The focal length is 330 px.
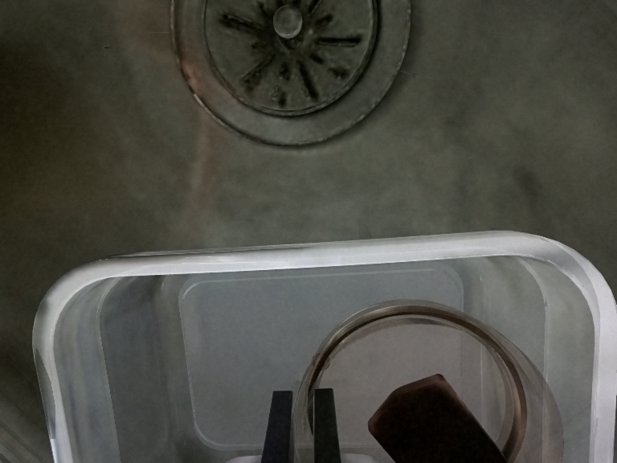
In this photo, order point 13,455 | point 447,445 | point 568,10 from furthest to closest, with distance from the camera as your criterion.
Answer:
point 13,455
point 568,10
point 447,445

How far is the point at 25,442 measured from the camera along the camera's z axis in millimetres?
177

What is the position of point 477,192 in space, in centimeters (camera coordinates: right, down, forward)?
(8.1, -1.9, 15.7)

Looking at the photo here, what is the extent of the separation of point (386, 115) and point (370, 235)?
0.193 ft

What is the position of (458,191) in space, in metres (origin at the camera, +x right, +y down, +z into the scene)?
(0.072, -0.019, 0.157)

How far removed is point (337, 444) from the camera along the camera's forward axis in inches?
3.45

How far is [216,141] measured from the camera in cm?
16.5

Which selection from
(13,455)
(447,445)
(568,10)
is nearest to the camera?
(447,445)

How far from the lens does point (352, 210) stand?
16.2 centimetres

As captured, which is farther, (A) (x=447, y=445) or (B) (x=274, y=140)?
(B) (x=274, y=140)

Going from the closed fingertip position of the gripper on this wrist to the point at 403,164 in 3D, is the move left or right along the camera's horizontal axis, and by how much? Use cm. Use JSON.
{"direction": "right", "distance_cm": 4.8}

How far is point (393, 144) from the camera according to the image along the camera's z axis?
15.8cm

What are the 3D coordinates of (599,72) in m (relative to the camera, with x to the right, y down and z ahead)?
(0.128, -0.070, 0.144)

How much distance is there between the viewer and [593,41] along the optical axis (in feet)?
0.465

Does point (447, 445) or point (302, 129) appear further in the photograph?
point (302, 129)

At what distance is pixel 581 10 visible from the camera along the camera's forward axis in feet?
0.459

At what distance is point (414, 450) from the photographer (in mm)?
116

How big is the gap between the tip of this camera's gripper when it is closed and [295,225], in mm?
85

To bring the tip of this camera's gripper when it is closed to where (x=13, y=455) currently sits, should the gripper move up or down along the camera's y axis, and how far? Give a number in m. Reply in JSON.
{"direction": "down", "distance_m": 0.053}

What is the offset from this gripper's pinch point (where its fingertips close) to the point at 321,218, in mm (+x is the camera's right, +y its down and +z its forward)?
(8, -72, 49)

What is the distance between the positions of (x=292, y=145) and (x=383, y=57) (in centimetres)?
6.0

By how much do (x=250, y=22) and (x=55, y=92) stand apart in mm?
104

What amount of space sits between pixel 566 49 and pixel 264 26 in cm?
14.1

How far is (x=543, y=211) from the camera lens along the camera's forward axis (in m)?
0.155

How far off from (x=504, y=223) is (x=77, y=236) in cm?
21.7

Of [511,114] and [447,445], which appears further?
[511,114]
